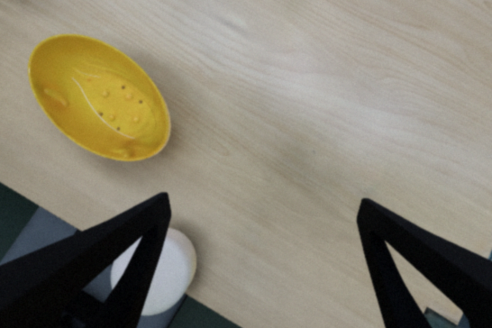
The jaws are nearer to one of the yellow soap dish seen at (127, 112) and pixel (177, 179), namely pixel (177, 179).
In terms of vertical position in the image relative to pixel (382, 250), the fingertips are further up.
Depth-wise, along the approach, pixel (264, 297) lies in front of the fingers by 0.049m.
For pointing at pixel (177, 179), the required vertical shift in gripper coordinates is down.
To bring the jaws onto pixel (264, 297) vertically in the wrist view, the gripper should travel 0.159m down.
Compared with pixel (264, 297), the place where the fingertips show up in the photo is higher.
